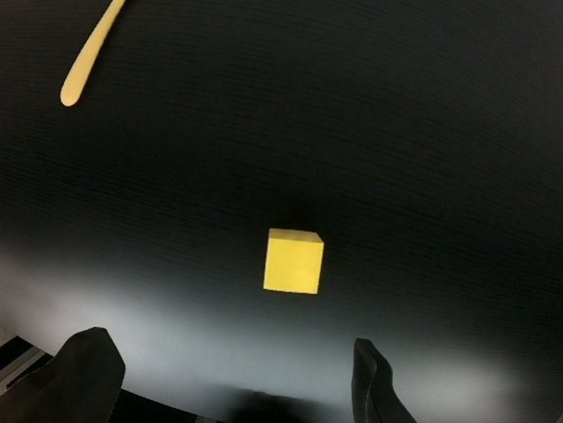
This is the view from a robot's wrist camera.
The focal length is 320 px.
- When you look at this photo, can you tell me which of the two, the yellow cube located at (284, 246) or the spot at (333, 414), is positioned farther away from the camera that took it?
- the spot at (333, 414)
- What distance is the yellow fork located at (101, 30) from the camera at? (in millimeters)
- around 207 millimeters
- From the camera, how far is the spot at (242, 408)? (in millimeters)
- around 249 millimeters
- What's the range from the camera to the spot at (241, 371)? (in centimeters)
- around 24.5 centimeters
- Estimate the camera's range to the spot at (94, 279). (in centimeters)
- around 23.7 centimeters
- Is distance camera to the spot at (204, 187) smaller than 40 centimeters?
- yes
